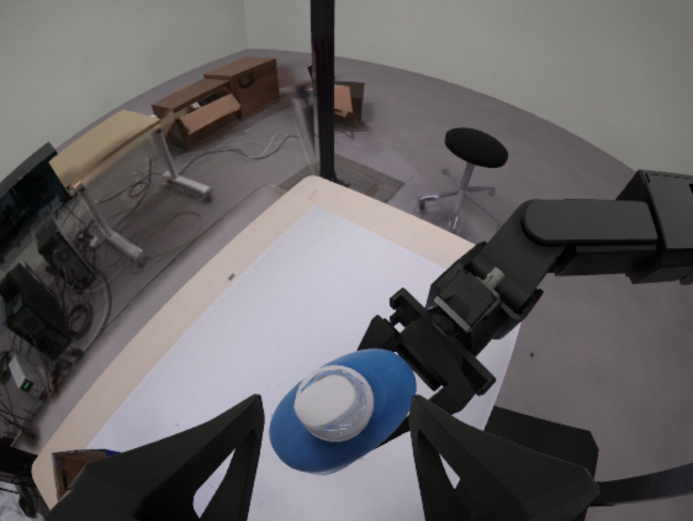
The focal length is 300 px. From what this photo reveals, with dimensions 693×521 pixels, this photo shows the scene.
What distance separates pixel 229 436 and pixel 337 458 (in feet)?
0.229

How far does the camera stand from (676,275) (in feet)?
0.612

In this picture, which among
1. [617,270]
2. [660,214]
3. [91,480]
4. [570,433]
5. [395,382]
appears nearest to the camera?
[91,480]

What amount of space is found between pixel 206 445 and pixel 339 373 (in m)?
0.073

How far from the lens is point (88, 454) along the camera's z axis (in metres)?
0.207

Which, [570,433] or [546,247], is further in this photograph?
[570,433]

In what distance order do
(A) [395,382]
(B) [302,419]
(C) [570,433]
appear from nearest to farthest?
(B) [302,419], (A) [395,382], (C) [570,433]

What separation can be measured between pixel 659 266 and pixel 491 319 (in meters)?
0.193

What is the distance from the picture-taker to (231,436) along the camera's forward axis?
0.073m

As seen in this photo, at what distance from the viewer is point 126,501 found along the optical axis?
30 mm

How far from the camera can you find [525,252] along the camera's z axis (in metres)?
0.225

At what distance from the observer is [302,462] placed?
0.120 metres

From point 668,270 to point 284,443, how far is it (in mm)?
364

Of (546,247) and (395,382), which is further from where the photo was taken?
(546,247)

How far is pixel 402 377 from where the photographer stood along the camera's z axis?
148mm

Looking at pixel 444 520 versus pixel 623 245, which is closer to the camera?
pixel 444 520

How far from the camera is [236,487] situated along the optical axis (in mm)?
76

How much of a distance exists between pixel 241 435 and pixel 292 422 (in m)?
0.049

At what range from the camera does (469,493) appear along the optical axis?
61.3 centimetres

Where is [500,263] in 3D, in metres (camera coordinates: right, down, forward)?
(0.128, 0.003, 0.229)

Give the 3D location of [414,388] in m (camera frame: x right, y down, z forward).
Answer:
(0.037, 0.069, 0.152)

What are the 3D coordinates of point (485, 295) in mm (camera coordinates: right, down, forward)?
(69, 18, 140)

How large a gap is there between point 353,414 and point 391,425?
1.32 inches
